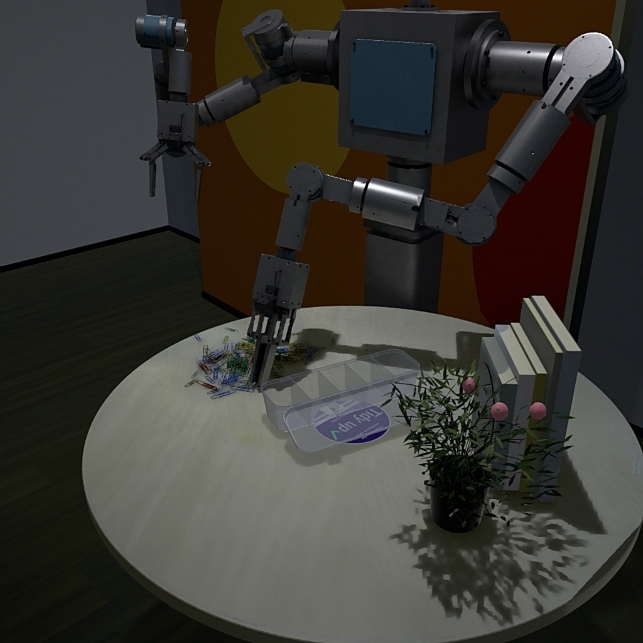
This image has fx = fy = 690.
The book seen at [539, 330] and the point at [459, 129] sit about 0.60 meters from each other.
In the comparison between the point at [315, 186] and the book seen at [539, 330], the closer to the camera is the book seen at [539, 330].
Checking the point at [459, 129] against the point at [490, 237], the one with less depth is the point at [490, 237].
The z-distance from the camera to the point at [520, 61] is 1.25 meters.
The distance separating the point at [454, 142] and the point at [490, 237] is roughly 0.28 meters.
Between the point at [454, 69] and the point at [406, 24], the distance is 0.13 meters.
